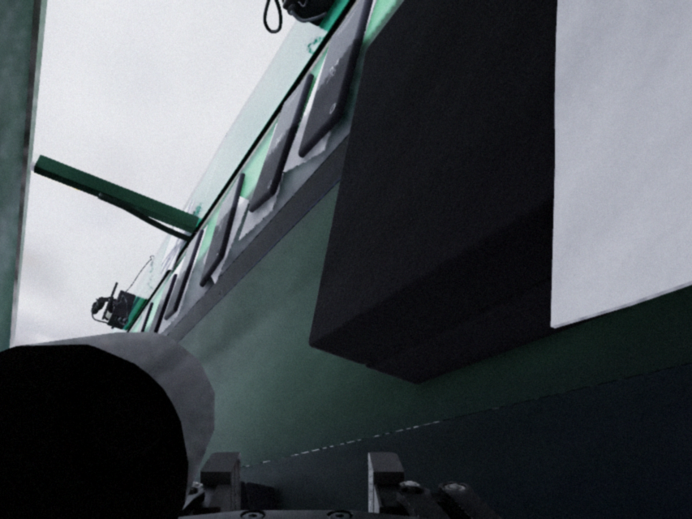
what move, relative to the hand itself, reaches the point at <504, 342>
Right 8.9 centimeters, up 2.9 centimeters, forward 12.1 centimeters
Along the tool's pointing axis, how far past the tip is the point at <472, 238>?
Roughly 5.9 centimeters
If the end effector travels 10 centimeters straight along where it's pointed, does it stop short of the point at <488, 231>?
No
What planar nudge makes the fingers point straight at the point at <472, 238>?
Right 6.0 centimeters, up 7.3 centimeters
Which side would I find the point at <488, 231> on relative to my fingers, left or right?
Right
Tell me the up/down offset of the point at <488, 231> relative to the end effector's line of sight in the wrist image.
Up 7.4 centimeters
